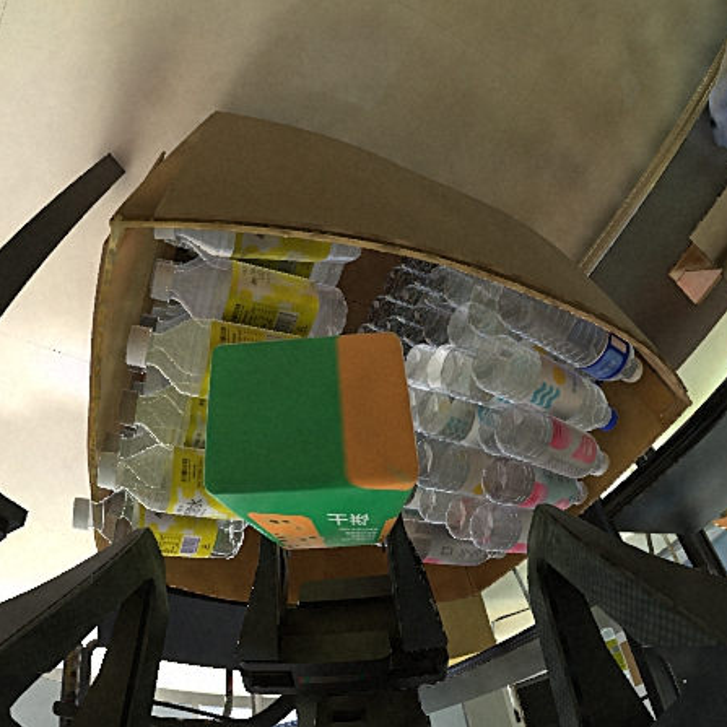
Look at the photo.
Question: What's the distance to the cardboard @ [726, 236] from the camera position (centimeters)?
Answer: 73.4 cm

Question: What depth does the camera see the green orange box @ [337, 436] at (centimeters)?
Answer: 10.7 cm

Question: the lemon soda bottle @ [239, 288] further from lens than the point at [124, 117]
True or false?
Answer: False

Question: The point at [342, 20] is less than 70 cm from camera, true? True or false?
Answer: True

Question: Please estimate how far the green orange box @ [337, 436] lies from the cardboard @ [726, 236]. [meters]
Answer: 1.039 m

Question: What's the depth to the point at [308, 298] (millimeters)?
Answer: 378 mm

